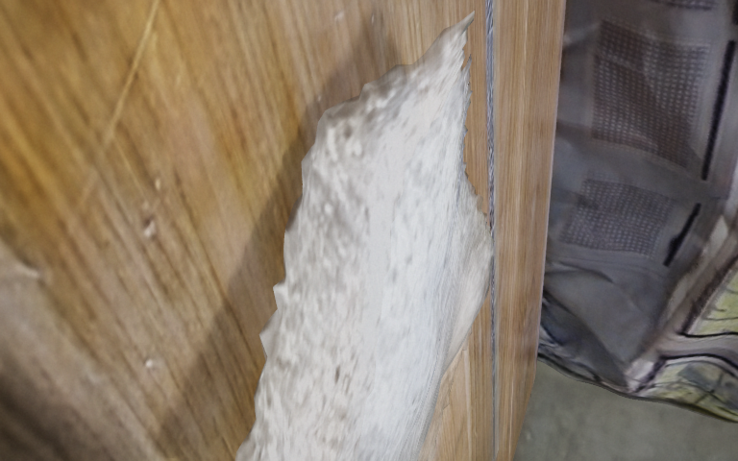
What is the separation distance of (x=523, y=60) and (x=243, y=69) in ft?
1.353

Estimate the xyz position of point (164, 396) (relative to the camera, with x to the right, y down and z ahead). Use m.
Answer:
(-0.051, 0.042, 0.197)

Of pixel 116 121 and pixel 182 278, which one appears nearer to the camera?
pixel 116 121

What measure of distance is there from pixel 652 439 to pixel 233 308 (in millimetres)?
1080

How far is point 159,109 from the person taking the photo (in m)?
0.171

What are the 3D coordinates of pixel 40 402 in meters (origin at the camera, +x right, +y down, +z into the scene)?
(-0.064, 0.034, 0.153)

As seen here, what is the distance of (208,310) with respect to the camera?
209 millimetres

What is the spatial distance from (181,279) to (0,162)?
0.067 m

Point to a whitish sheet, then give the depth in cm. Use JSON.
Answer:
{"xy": [336, 379], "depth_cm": 25.7}

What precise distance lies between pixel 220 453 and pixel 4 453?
0.093 meters

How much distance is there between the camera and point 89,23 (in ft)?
0.477

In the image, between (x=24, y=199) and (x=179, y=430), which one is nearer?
(x=24, y=199)

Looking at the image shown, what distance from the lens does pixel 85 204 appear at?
15.4 cm

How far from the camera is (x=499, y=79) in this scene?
0.508m

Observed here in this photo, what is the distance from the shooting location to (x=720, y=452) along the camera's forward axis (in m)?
1.133

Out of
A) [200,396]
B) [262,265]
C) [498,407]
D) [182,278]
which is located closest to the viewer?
[182,278]

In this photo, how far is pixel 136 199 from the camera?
0.170 meters

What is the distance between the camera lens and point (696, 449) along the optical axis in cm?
114.0
